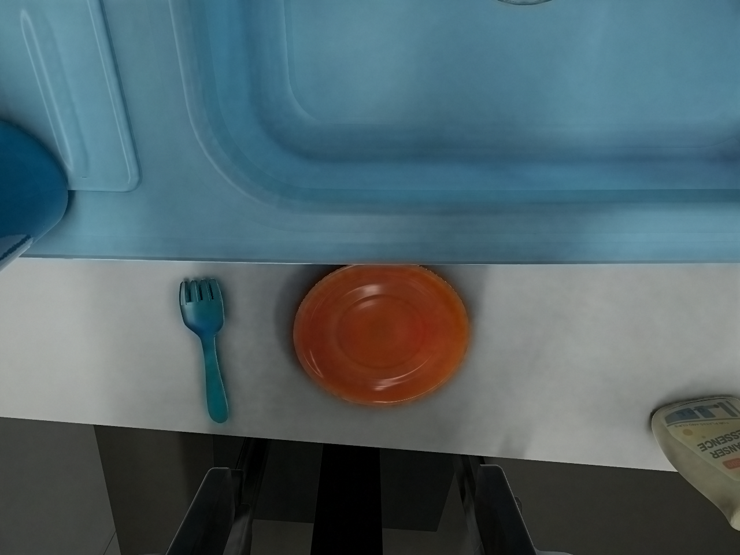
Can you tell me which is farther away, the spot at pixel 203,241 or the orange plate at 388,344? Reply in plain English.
Of the spot at pixel 203,241 and the orange plate at 388,344, the more remote from the camera is the orange plate at 388,344.

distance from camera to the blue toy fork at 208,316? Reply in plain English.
The z-distance from the camera to the blue toy fork at 208,316 is 25.0 cm.

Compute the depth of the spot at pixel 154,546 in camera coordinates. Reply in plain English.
The range from the camera to the spot at pixel 154,546 is 142.7 cm.

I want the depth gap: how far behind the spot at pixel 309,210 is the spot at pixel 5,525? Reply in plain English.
Depth-wise, the spot at pixel 5,525 exceeds the spot at pixel 309,210 by 75.9 cm.

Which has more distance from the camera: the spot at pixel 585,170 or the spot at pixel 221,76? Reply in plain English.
Comparing the spot at pixel 221,76 with the spot at pixel 585,170, the object at greater depth is the spot at pixel 585,170.

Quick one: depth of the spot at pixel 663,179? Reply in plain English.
The spot at pixel 663,179 is at a depth of 14.7 cm.

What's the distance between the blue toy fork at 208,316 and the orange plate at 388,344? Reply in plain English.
The actual distance between the blue toy fork at 208,316 and the orange plate at 388,344 is close to 10.4 cm.

